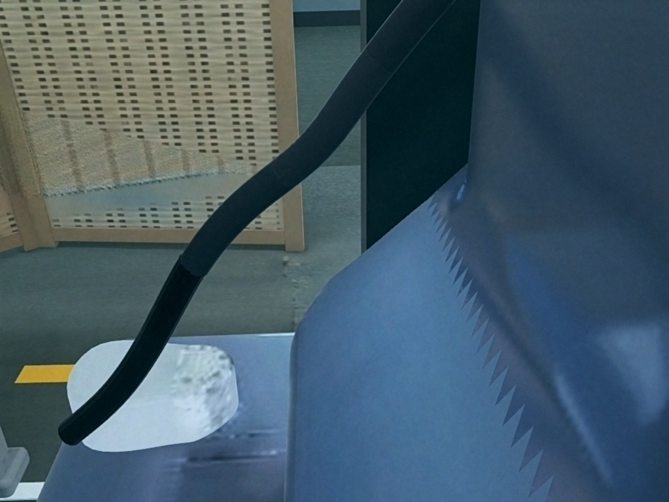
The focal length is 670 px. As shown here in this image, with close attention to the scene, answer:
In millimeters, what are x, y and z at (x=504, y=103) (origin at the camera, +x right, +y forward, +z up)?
(52, 204, 45)

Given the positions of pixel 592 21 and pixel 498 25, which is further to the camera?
pixel 498 25

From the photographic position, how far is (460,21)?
1.107ft

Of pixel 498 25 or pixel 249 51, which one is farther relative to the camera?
pixel 249 51

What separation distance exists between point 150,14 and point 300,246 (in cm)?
53.8

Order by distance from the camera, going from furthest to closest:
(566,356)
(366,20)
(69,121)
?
(69,121)
(366,20)
(566,356)

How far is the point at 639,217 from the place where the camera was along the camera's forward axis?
119 millimetres

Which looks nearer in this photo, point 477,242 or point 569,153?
point 569,153

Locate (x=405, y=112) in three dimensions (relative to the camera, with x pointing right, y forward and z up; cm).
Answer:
(3.8, 36.0, 7.4)

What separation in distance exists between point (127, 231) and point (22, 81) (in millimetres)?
358

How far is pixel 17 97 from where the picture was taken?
1321 mm

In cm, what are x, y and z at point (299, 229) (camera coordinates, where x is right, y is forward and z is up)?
(-7.4, 141.4, 4.6)

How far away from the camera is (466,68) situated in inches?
13.73

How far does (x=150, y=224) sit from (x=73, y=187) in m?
0.174

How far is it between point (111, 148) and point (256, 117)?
30.9 centimetres

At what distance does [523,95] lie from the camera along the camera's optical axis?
185 millimetres

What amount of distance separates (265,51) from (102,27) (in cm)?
30.5

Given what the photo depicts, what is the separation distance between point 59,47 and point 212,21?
0.301 meters

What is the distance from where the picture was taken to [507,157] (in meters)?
0.202

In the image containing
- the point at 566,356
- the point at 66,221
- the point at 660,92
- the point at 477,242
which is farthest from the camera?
the point at 66,221

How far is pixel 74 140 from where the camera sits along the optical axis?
1358mm

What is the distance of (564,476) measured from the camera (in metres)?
0.151

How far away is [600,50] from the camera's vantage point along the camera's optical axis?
0.134m
